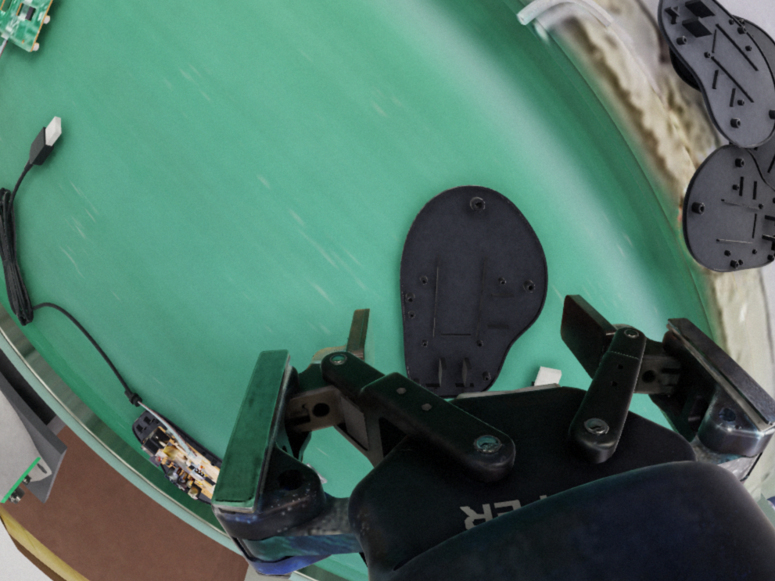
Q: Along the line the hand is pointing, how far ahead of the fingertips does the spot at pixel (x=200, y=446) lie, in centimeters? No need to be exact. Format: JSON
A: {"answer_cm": 1}
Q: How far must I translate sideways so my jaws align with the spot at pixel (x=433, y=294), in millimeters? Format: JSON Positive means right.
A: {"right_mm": -15}
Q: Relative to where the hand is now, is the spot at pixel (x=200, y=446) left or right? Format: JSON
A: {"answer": "left"}
